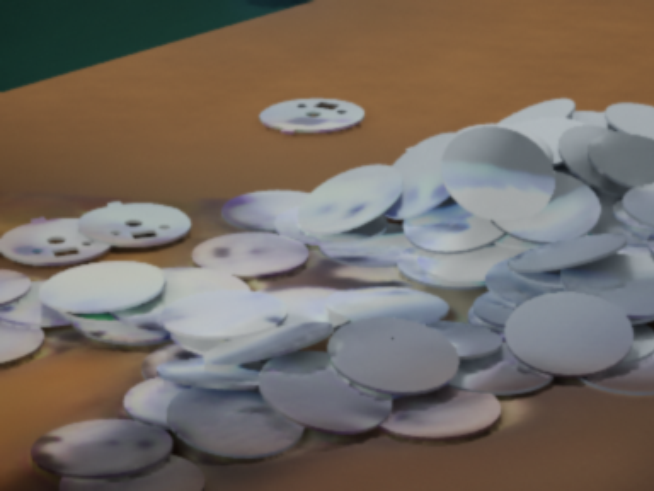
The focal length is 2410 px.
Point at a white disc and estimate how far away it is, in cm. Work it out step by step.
Pixel: (75, 452)
Edges: (30, 449), (172, 449)
Size in the image = 172 - 30 = 142 px
True size ≈ 5.4 cm
Distance from the camera = focal length × true size / size in the image = 2410 × 5.4 / 142 = 91.6 cm
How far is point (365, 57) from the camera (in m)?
1.40
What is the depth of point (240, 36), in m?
1.44
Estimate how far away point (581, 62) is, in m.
1.39
